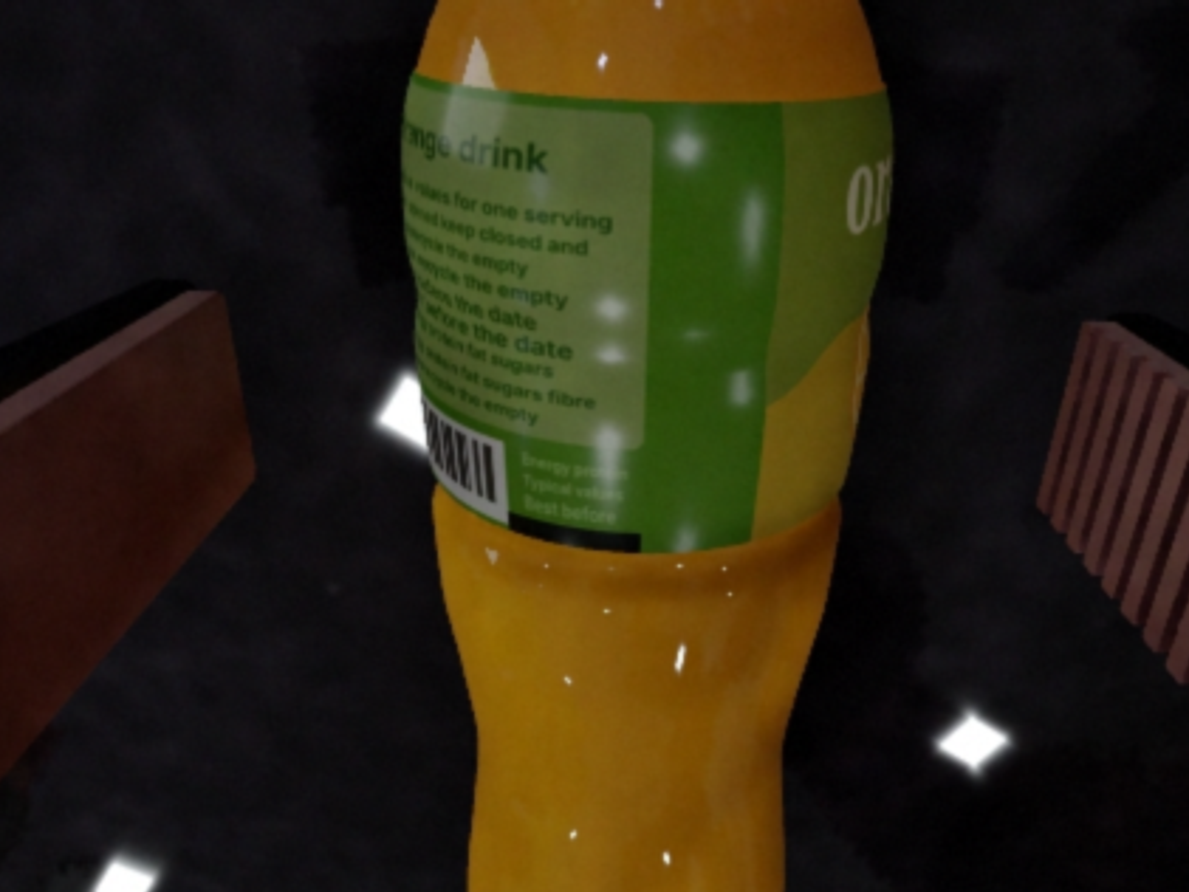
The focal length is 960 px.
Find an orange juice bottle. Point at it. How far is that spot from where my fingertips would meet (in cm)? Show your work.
Where the fingertips would meet: pixel (651, 357), depth ≈ 10.7 cm
Orange juice bottle: pixel (617, 190), depth ≈ 7.3 cm
Ahead = object depth - fingertip depth = 7.3 - 10.7 = -3.4 cm
Right of the fingertips ≈ -0.3 cm
Down from the fingertips ≈ -0.6 cm
Straight-line distance = √(ahead² + right² + down²) = √((-3.4)² + (-0.3)² + (-0.6)²) = 3.5 cm
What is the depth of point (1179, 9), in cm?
10.7
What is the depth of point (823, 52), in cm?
7.6
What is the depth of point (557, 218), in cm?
7.5
